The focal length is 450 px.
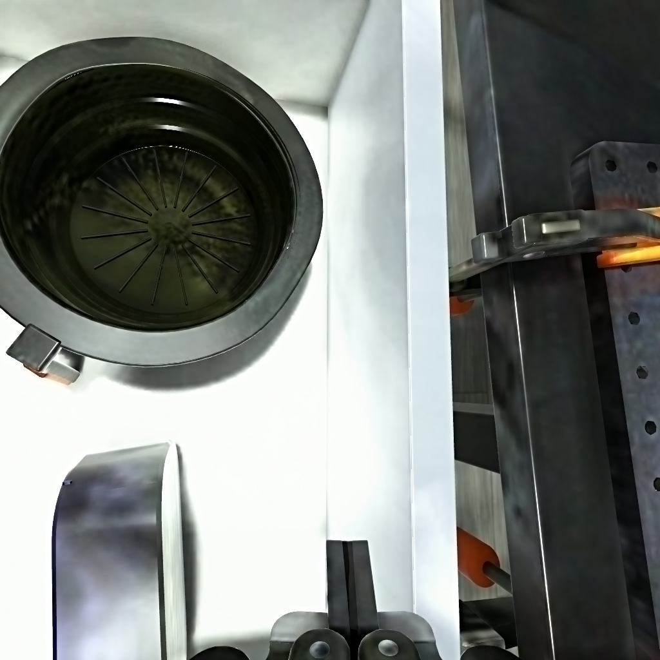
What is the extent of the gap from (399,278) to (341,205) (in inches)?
4.73

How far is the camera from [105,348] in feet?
0.728

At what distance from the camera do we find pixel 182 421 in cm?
29.0

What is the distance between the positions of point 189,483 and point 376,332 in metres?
0.163

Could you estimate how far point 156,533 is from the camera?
195 millimetres

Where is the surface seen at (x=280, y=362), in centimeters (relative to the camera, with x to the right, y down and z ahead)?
(-3.4, 2.3, 31.0)

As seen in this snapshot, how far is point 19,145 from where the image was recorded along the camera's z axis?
23.6 cm

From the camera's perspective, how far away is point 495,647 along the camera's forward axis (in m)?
0.088

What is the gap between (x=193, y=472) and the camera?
0.288 metres

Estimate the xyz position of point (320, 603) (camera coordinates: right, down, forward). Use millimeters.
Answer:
(-6, 182, 296)

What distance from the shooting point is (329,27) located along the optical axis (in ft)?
0.878

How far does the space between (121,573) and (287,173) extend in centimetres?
22.6

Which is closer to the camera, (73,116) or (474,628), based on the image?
(474,628)

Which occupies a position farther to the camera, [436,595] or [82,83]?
[82,83]

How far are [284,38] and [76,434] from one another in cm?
27.6

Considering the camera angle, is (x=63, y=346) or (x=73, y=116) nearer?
(x=63, y=346)

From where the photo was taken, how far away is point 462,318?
3.485 ft
